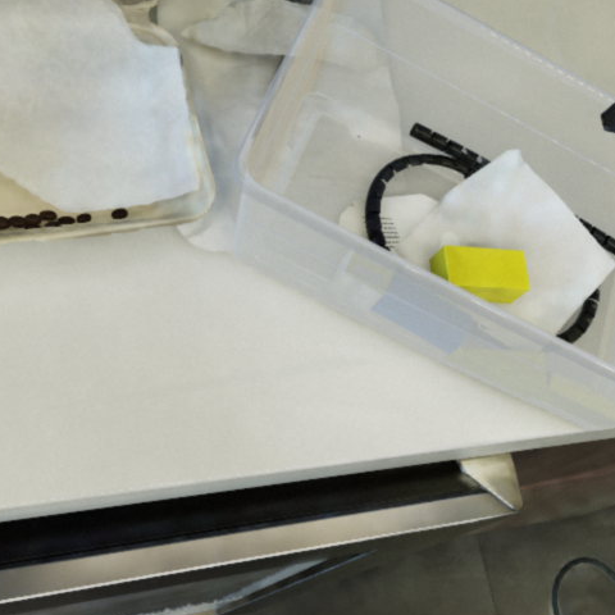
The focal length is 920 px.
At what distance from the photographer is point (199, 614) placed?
3.842 feet

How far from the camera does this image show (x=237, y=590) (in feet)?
3.08

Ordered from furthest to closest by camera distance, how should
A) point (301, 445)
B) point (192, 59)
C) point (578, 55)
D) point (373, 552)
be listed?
1. point (578, 55)
2. point (373, 552)
3. point (192, 59)
4. point (301, 445)

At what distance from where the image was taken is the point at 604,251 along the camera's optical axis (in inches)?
26.35

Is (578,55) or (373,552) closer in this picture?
(373,552)

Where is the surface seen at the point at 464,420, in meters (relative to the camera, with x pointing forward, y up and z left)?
(0.609, -0.075, -0.104)

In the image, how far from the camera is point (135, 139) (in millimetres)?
575

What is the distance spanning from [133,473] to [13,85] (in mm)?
243

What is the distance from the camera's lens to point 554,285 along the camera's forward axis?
66.2 centimetres

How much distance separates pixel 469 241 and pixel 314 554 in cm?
24.3

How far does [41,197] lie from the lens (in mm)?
557

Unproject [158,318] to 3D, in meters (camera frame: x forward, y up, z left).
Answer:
(0.570, -0.007, 0.091)

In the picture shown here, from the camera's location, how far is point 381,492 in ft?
2.04

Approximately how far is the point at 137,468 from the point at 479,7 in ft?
1.58

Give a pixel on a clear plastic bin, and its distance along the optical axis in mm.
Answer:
(397, 54), 626 mm

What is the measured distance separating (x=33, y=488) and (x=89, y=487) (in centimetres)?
2.9

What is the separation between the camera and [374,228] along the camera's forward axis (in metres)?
0.63

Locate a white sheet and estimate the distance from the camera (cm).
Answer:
(80, 136), 56.8 cm
